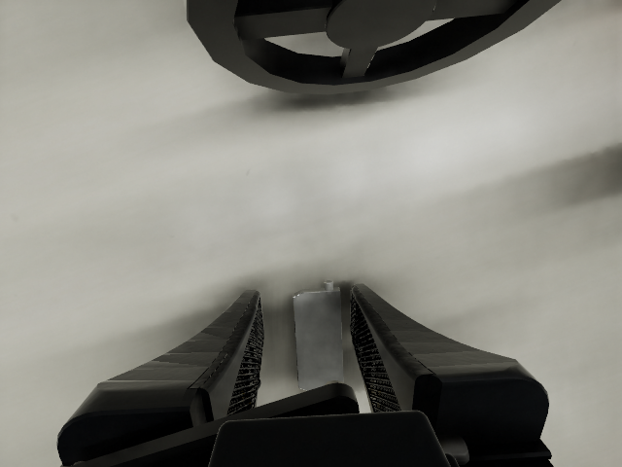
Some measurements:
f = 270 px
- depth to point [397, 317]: 8.6 centimetres
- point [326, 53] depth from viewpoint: 11.5 centimetres
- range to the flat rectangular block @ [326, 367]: 12.8 centimetres
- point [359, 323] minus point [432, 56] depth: 2.1 centimetres
